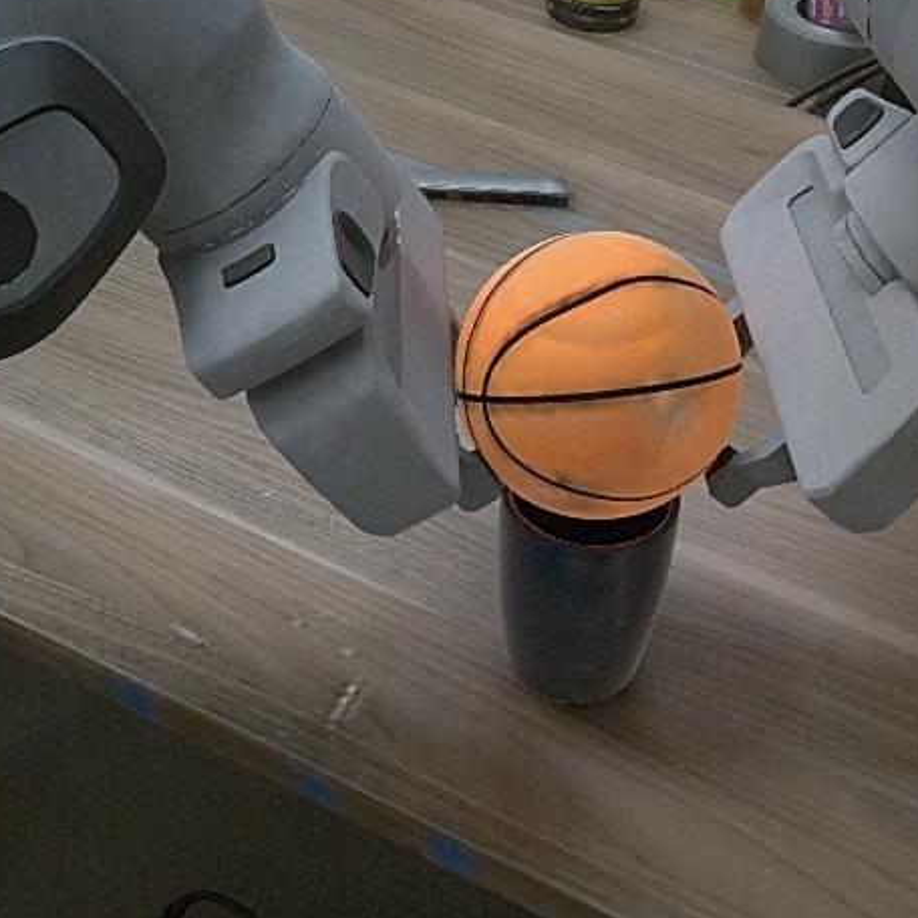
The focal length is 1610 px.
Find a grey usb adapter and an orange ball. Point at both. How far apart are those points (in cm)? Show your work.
Grey usb adapter: pixel (443, 190), depth ≈ 109.2 cm
Orange ball: pixel (649, 399), depth ≈ 61.9 cm
Difference in the image plane ≈ 21.1 cm
Depth difference = 109.2 − 61.9 = 47.3 cm
Straight-line distance = √(difference in the image plane² + depth difference²) = √(21.1² + 47.3²) = 51.8 cm
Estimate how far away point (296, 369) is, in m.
0.553
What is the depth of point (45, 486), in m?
0.829
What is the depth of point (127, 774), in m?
1.751
